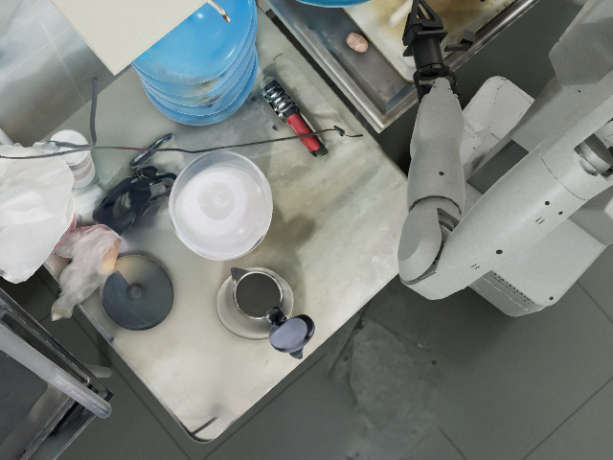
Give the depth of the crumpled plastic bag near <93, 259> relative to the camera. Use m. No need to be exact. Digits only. 2.1
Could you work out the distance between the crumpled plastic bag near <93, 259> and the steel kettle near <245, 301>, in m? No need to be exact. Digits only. 0.3
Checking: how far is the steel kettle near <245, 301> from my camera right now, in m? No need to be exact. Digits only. 2.2
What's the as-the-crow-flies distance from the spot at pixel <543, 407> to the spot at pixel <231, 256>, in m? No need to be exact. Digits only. 1.3
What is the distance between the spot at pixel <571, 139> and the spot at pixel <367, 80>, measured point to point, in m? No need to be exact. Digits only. 0.8
